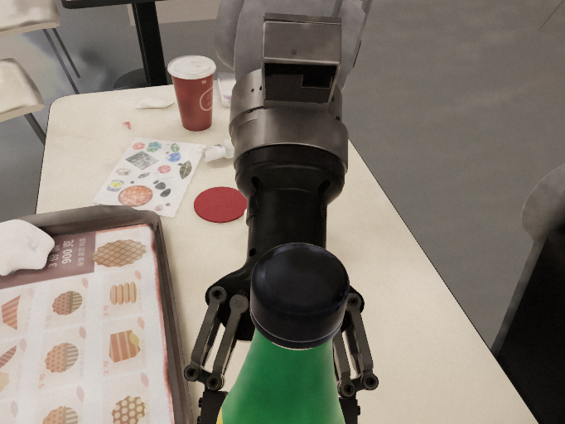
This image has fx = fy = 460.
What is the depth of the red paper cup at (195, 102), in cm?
90.7
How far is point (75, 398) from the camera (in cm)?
53.3
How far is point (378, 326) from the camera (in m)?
0.626
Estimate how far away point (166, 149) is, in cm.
89.1
